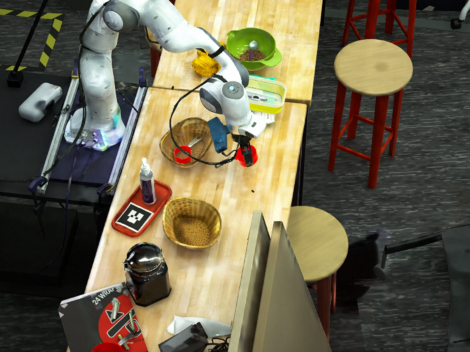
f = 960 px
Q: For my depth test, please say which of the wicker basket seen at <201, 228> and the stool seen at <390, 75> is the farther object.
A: The stool
